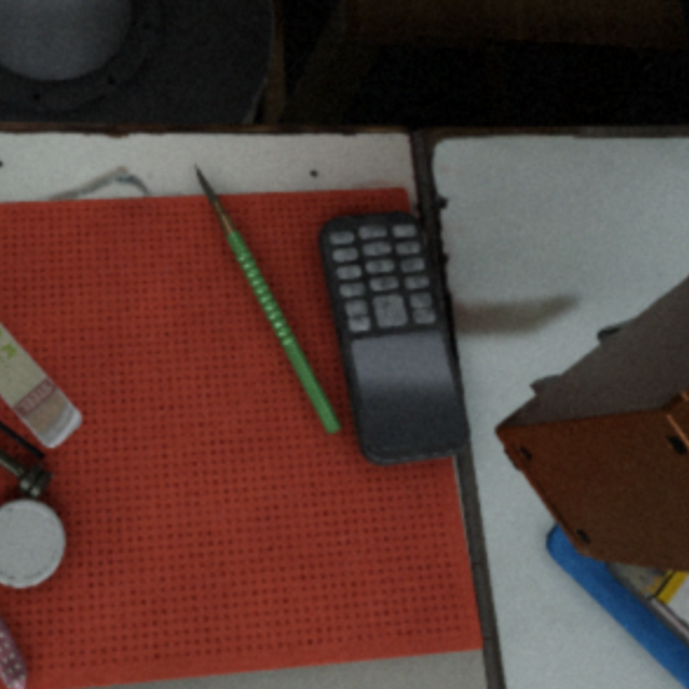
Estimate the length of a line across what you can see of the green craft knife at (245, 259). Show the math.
Actual size ≈ 13.4 cm
Edges: (195, 164), (335, 430)
Size in the image = √((335 - 195)² + (430 - 164)²) = 301 px
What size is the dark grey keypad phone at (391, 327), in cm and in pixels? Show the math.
Actual size ≈ 10.9 cm
Edges: (369, 213), (418, 461)
Size in the image = √((418 - 369)² + (461 - 213)²) = 253 px
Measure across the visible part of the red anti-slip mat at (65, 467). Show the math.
Actual size ≈ 19.9 cm
Edges: (40, 201), (87, 686)
Size in the image = √((87 - 40)² + (686 - 201)²) = 487 px
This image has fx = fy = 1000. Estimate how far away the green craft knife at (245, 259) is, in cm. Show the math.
Distance = focal length × actual size / size in the image = 1000 × 13.4 / 301 = 44.5 cm
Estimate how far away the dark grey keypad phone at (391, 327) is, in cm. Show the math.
Distance = focal length × actual size / size in the image = 1000 × 10.9 / 253 = 43.1 cm
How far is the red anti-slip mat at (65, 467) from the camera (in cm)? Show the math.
Distance = focal length × actual size / size in the image = 1000 × 19.9 / 487 = 40.9 cm
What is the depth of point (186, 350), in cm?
43.4
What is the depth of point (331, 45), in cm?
106.4
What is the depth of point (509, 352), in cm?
45.1
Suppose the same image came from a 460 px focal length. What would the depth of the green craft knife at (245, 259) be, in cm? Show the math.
Distance = focal length × actual size / size in the image = 460 × 13.4 / 301 = 20.5 cm
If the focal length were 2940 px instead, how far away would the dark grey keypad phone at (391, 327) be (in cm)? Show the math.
Distance = focal length × actual size / size in the image = 2940 × 10.9 / 253 = 126.7 cm
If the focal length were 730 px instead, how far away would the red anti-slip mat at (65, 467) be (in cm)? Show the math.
Distance = focal length × actual size / size in the image = 730 × 19.9 / 487 = 29.8 cm
